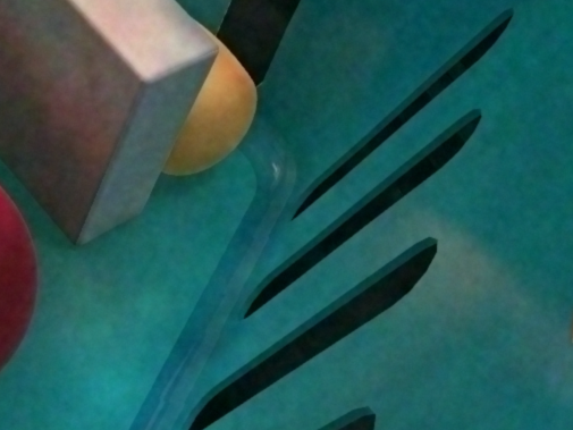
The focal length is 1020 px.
sensor-to-white rectangular block seen at x=110, y=57 distance: 18 centimeters
point x=284, y=51 z-depth: 25 centimeters
point x=434, y=49 distance to camera: 22 centimeters
point x=69, y=348 z distance from camera: 21 centimeters
estimated depth of point x=40, y=309: 21 centimeters
point x=218, y=215 depth from viewpoint: 24 centimeters
point x=281, y=162 depth from viewpoint: 26 centimeters
camera depth of point x=149, y=251: 23 centimeters
